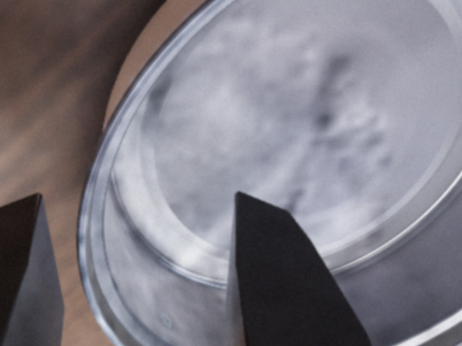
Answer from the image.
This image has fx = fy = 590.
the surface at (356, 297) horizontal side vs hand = right
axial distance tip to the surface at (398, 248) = 3 centimetres
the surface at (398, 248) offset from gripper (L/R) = right: 6 centimetres
